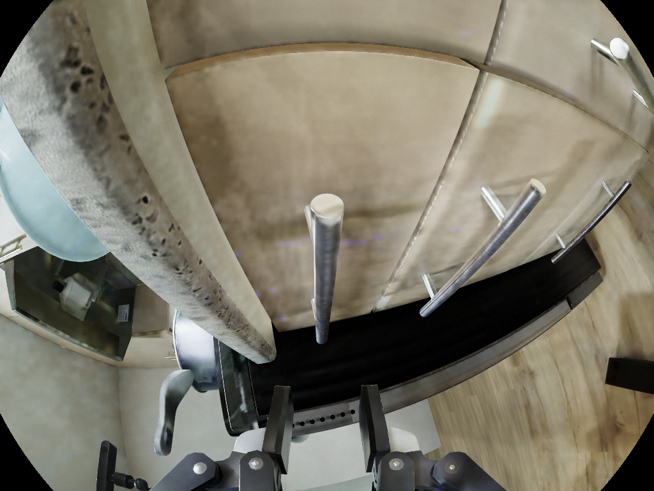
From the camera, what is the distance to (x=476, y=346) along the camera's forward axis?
0.307 m

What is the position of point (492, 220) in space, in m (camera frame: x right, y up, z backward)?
(0.152, 0.023, -0.198)

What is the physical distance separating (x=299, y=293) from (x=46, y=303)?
1048mm

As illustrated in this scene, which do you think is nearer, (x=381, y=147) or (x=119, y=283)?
(x=381, y=147)

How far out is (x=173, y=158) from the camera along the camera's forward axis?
8.1 centimetres

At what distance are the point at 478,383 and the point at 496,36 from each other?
140.3 cm

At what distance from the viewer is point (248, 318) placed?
0.179m

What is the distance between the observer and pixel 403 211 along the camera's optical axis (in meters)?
0.156

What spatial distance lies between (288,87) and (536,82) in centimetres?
13.0

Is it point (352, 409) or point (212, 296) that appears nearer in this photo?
point (212, 296)

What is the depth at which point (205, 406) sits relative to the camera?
1473 millimetres

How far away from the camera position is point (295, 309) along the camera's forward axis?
0.257 metres

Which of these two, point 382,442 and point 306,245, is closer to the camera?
point 382,442

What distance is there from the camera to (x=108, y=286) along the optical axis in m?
0.994

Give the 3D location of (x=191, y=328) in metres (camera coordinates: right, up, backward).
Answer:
(-0.224, -0.138, -0.361)

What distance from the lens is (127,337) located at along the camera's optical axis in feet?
3.078

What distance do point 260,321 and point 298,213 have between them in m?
0.146
